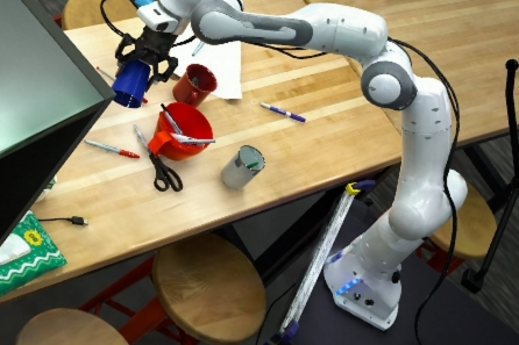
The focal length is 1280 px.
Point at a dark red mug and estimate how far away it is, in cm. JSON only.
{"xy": [198, 93], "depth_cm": 313.1}
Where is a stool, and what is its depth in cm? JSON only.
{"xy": [227, 302], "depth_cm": 330.5}
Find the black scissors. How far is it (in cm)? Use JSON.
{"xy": [161, 173], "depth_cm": 298.5}
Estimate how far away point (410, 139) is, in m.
2.829
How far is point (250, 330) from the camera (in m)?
3.287
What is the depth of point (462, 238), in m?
3.942
